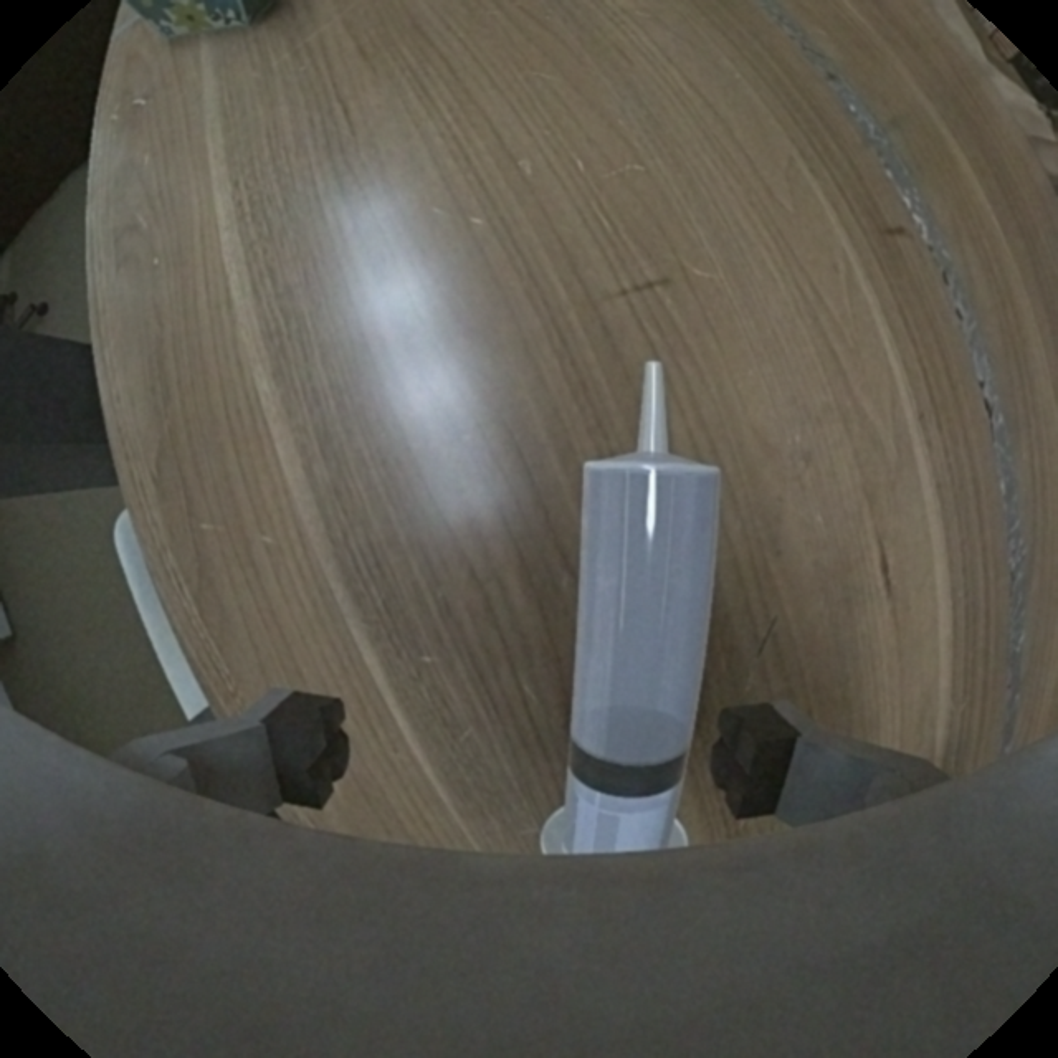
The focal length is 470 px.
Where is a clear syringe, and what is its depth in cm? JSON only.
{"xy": [637, 541], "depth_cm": 13.7}
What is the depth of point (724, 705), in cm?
19.4
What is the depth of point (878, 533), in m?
0.182
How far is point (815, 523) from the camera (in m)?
0.182
